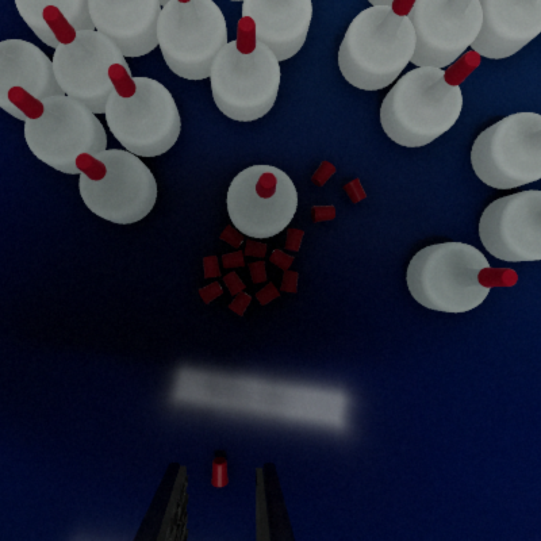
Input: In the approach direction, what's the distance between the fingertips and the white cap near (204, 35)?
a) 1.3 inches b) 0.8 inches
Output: a
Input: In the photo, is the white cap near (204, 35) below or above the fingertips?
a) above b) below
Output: a
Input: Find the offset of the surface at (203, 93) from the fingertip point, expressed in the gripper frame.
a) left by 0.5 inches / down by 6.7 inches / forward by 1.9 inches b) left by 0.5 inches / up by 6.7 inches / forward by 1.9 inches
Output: b
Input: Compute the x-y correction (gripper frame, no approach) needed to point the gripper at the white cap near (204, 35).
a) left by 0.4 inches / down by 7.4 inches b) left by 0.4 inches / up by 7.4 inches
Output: b
